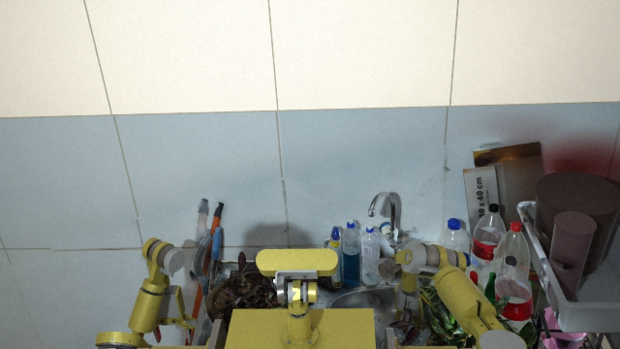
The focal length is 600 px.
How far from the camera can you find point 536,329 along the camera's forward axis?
5.324 ft

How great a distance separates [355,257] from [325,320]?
80.1cm

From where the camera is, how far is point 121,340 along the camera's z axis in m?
1.255

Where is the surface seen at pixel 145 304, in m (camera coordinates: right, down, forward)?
(-0.427, 0.339, 1.561)

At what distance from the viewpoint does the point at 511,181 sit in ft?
6.302

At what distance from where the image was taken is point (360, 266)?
2.070m

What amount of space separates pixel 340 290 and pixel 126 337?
95.1 centimetres

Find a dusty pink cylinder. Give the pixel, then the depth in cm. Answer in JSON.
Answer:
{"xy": [574, 228], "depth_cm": 159.2}

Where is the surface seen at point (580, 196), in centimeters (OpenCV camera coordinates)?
(77.5, 6.2, 171.8)

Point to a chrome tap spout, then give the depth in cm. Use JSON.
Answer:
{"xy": [370, 211], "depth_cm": 178.4}

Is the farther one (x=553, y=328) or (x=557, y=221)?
(x=553, y=328)

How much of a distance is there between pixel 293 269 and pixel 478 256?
984 mm

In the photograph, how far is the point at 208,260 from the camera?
210.7cm

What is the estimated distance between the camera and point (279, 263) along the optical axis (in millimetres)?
1137

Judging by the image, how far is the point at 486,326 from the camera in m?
1.245

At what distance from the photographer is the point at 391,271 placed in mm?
1724

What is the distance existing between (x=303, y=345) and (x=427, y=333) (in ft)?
3.195

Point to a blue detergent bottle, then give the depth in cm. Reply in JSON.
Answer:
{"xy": [355, 278], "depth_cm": 206.7}

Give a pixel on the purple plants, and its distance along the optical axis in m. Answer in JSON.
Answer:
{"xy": [242, 257], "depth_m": 1.886}

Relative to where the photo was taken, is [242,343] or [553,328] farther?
[553,328]

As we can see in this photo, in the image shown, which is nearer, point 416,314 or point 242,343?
point 242,343
